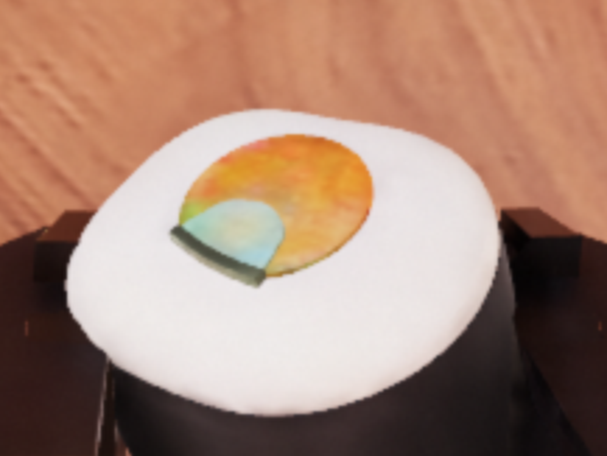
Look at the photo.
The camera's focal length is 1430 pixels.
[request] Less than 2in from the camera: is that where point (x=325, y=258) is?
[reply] No
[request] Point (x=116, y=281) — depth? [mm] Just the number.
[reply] 108
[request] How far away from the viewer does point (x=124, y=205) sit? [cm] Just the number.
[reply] 11.4
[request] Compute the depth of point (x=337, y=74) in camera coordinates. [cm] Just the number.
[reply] 19.0
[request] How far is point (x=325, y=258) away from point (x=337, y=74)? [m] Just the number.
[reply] 0.089
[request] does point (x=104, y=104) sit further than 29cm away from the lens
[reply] No
